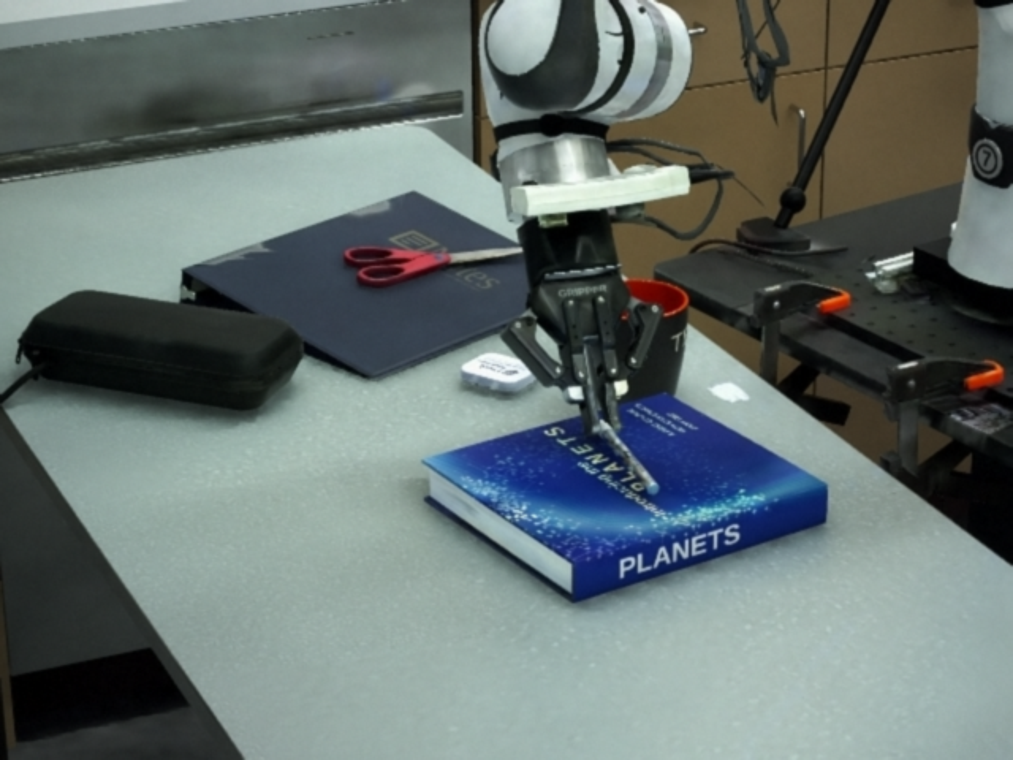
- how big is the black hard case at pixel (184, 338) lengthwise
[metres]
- 0.24 m
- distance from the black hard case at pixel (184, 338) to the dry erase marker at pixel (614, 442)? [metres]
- 0.41 m
